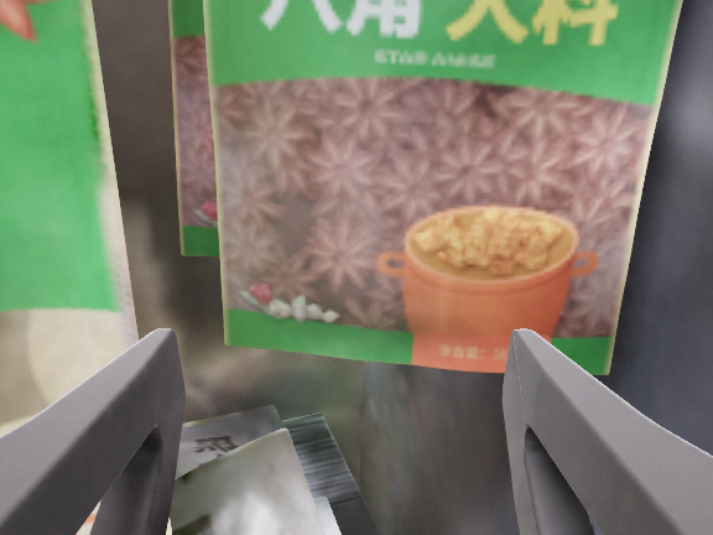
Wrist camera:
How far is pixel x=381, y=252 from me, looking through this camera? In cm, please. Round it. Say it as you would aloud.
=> twenty-two centimetres
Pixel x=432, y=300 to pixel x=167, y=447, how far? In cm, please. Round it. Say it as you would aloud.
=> thirteen centimetres
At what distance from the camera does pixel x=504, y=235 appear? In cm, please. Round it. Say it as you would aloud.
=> twenty-two centimetres
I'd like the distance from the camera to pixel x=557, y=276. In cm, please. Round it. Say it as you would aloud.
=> twenty-three centimetres
